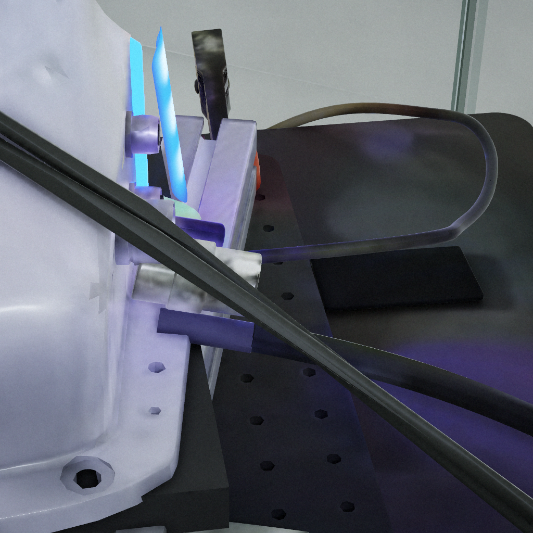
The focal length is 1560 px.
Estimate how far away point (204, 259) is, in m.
0.473
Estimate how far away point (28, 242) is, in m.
0.476
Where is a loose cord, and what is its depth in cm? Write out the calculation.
Location: (413, 380)
Edge pixels: (419, 392), (429, 364)
Span in pixels = √((429 − 419)² + (392 − 364)²) = 30 px
Actual span ≈ 1.1 cm
Distance = focal length × actual span / span in pixels = 1560 × 1.1 / 30 = 57.2 cm
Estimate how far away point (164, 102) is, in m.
0.571
